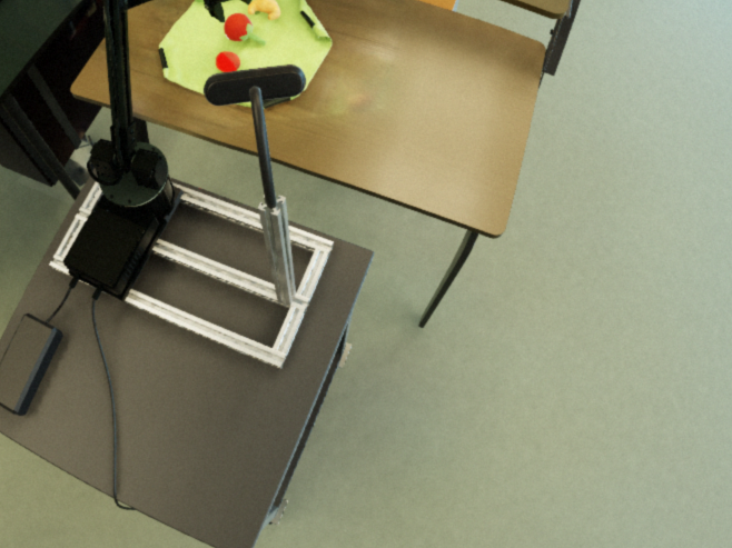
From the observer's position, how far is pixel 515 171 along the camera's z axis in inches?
37.08

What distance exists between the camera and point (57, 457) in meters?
0.71

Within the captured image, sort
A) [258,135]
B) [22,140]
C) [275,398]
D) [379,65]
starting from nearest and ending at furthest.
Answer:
[258,135] < [275,398] < [379,65] < [22,140]

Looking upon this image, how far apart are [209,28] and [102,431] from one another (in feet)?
2.41

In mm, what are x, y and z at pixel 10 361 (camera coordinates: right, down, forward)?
(-496, 133, 715)

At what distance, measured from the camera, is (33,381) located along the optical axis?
0.72m

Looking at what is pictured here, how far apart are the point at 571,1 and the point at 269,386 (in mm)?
835

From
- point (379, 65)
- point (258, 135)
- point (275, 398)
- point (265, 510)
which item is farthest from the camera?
point (379, 65)

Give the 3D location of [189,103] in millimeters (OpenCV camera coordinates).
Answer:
(-299, -290, 940)

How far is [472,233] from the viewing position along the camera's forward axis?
1.10m

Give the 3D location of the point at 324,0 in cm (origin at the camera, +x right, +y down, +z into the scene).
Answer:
(-7.3, -52.5, 104.1)

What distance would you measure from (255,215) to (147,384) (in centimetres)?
28.7

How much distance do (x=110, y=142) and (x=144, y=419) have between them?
14.84 inches

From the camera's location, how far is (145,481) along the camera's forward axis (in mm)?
716

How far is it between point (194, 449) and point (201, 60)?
0.66 meters

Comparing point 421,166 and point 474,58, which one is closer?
point 421,166

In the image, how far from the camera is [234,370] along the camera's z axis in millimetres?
779

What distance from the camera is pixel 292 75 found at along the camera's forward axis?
491 millimetres

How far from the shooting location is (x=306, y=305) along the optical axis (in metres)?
0.81

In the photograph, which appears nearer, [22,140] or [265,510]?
[265,510]

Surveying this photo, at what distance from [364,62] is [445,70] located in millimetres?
147

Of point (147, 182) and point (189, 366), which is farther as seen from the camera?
point (189, 366)

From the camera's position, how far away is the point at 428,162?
934mm
